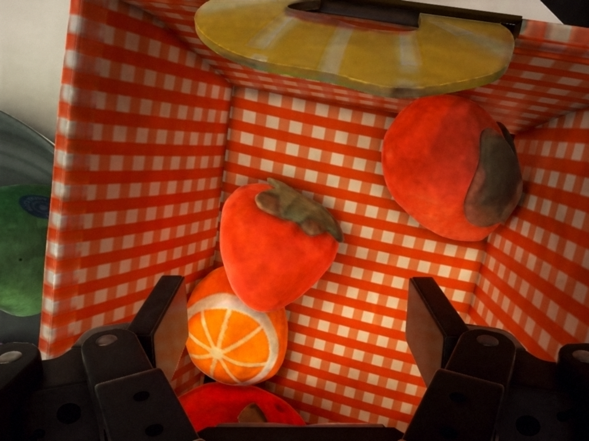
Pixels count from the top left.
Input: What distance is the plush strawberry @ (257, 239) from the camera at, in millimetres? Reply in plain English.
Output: Measured from the camera, the plush strawberry @ (257, 239) is 188 mm away.
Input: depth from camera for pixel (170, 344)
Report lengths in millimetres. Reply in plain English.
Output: From the look of it, pixel (170, 344) is 131 mm from the camera.
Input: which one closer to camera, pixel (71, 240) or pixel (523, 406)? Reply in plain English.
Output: Of pixel (71, 240) and pixel (523, 406), the shallower in depth is pixel (523, 406).
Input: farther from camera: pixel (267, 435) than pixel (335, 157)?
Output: no
